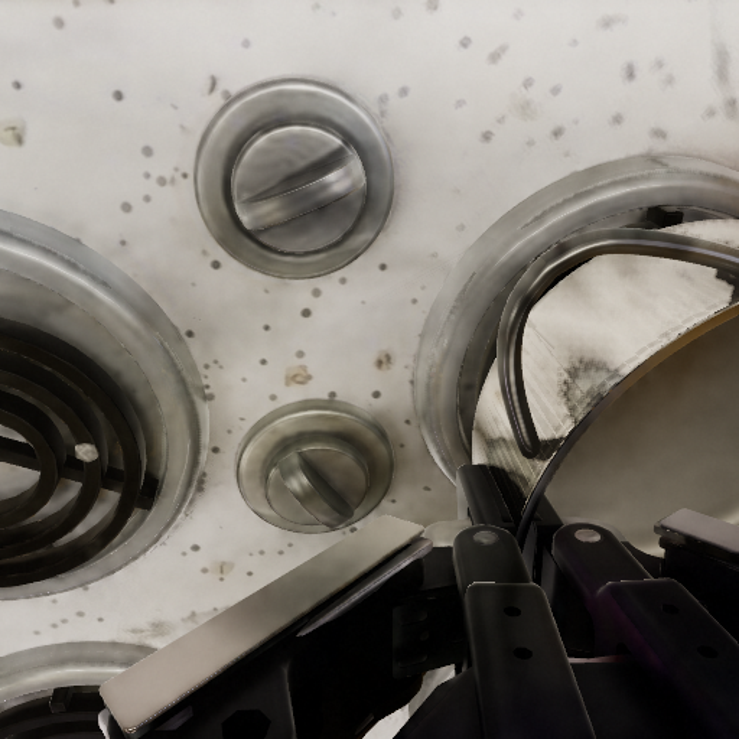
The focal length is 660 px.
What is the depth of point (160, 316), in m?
0.19
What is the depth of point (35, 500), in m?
0.20
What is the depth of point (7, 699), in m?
0.24
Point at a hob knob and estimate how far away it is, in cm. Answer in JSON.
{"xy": [305, 208], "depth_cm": 16.3}
